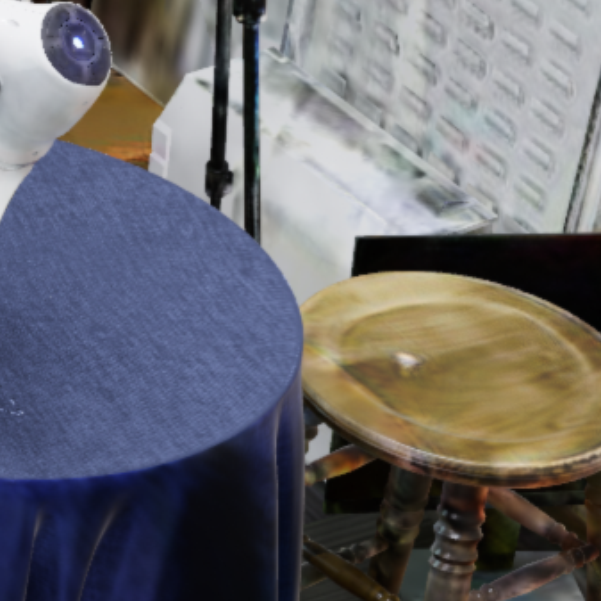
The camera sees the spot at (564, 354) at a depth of 15ft.
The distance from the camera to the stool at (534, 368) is 15ft.
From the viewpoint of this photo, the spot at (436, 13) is 18ft away.
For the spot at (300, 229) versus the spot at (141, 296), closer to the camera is the spot at (141, 296).
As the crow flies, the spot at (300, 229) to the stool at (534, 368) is 3ft.
